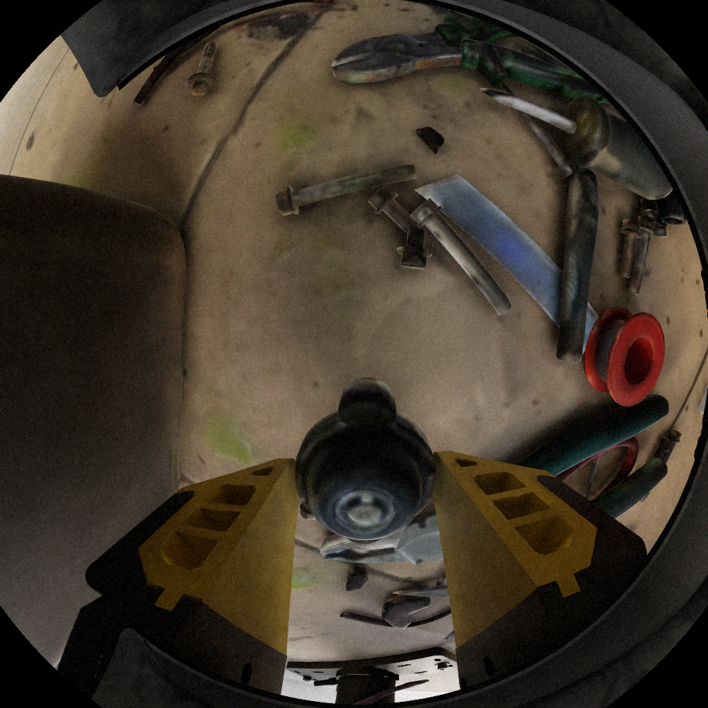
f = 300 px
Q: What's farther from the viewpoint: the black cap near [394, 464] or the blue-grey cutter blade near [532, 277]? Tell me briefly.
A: The blue-grey cutter blade is the more distant one.
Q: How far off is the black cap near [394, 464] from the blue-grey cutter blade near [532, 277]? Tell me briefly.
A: Straight line: 3.5 inches.
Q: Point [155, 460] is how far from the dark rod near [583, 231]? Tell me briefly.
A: I'd say 7.8 inches.
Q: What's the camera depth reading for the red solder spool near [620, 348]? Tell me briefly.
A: Roughly 3.4 inches from the viewpoint.
